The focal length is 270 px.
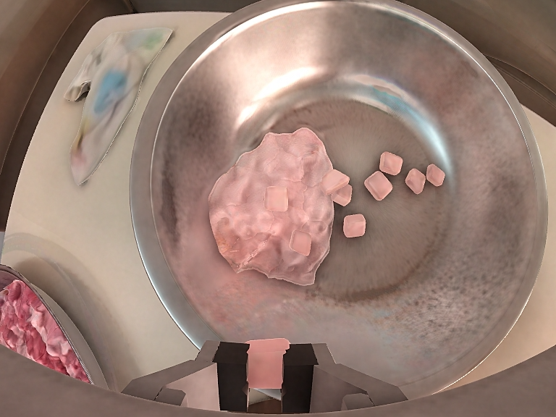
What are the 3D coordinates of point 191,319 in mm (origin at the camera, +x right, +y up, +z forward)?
(-45, -57, 127)

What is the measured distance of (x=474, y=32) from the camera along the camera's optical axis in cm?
41.5

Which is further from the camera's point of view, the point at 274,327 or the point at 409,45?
the point at 409,45

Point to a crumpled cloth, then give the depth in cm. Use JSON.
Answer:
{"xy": [115, 69], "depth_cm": 22.5}

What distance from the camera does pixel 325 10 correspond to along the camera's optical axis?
0.170m

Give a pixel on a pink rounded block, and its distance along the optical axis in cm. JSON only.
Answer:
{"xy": [374, 181], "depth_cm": 20.1}

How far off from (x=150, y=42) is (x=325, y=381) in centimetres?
32.9

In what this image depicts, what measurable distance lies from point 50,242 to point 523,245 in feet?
1.375

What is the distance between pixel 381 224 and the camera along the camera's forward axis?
0.681ft

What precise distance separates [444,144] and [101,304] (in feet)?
1.129

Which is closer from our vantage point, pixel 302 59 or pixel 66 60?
pixel 302 59

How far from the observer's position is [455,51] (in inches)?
6.32

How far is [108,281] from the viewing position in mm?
206

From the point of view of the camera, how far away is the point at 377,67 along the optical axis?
0.681 ft

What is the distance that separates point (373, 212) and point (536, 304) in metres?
0.233

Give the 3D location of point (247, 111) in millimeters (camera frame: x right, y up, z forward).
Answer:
(-24, 78, 209)

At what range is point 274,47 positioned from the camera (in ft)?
0.611

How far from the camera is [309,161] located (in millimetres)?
191

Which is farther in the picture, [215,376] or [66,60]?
[66,60]
